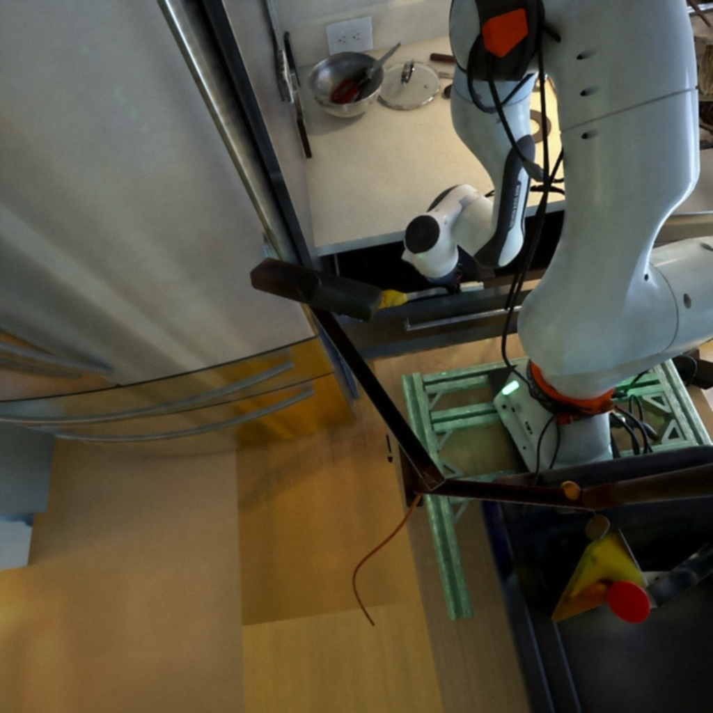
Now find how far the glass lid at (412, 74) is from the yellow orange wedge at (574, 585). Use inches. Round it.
Around 47 inches.
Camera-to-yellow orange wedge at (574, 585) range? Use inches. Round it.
The camera is 19 inches from the yellow orange wedge at (574, 585).
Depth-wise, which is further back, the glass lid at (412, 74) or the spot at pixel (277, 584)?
It's the spot at pixel (277, 584).
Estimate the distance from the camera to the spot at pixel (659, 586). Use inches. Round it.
20 inches.
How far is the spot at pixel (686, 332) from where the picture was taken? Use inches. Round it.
Maybe 16 inches.
